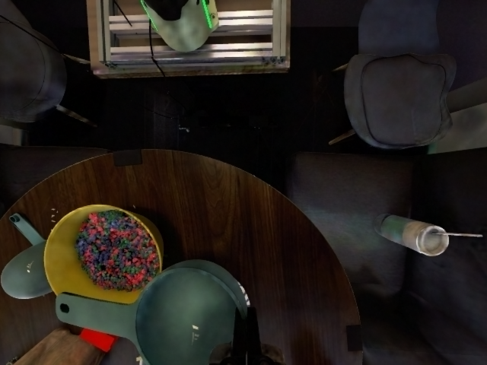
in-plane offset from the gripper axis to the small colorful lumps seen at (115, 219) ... Left: 21 centimetres, then up: 4 centimetres
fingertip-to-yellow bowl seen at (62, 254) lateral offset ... Left: 29 centimetres
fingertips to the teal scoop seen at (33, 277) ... 37 centimetres
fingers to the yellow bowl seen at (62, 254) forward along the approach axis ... 15 centimetres
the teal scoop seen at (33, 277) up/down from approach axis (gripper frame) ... Down: 5 centimetres
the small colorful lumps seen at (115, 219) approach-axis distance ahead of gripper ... 15 centimetres
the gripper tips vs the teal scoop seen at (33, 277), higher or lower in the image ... Lower
